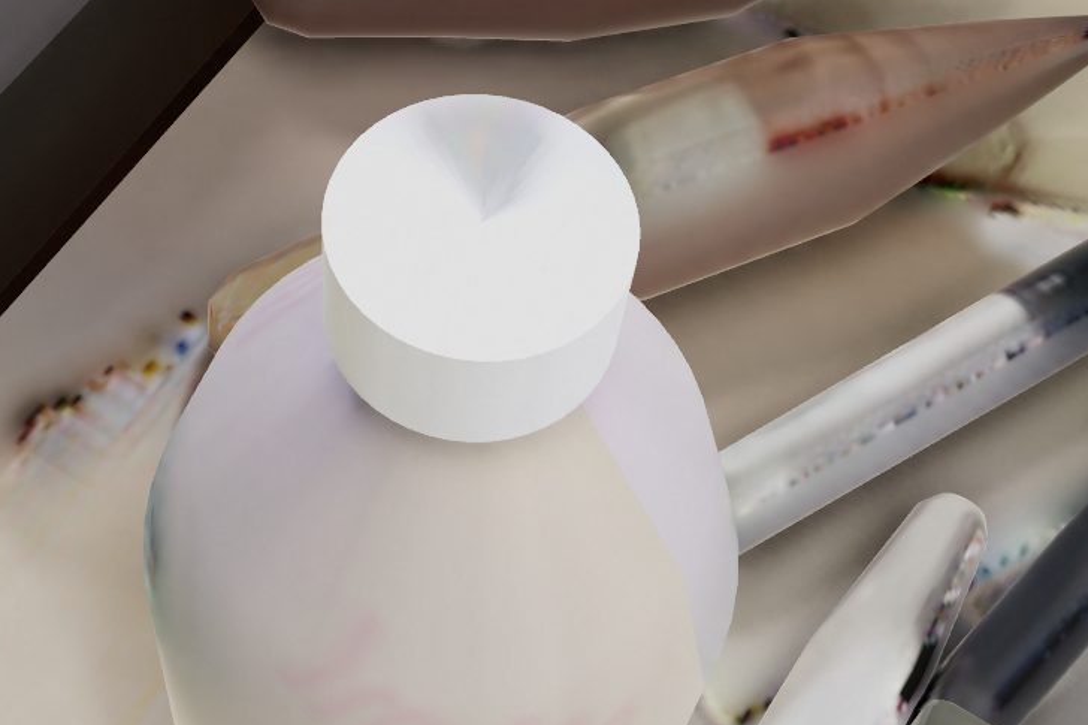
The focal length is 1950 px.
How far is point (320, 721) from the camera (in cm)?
21.7
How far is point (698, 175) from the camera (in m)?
0.428
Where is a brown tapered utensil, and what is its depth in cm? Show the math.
Pixel: (789, 165)
Edge pixels: (824, 34), (885, 203)
Apparent size = sqrt((885 - 824)^2 + (203 - 34)^2) = 180 px
Physical size: about 4.1 cm
Depth = focal length * physical size / apparent size = 1950 * 4.1 / 180 = 44.4 cm
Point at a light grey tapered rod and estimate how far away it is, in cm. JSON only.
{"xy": [881, 680], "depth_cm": 39.2}
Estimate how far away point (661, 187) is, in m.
0.426
